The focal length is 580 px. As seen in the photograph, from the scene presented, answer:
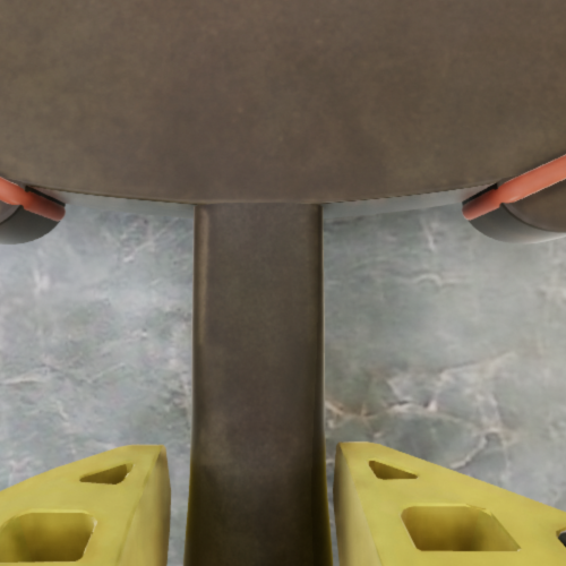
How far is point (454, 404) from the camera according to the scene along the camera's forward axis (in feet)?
0.467

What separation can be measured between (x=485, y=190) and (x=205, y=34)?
4.7cm

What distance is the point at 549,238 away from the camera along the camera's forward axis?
0.295ft

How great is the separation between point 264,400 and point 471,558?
33 mm

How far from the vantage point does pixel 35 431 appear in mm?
143

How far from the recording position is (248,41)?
0.084m

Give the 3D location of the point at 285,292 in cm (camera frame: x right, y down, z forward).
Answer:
(0.0, 0.1, 8.3)

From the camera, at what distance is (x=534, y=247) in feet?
0.458

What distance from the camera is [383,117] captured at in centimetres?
8.3

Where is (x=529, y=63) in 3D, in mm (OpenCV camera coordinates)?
(35, -31, 84)

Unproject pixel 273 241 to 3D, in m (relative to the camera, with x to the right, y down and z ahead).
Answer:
(-0.002, -0.006, 0.083)

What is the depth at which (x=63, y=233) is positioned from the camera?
0.139 metres

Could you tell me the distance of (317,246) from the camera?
8.4 cm

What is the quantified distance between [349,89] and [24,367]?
0.347 ft

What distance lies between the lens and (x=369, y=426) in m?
0.143
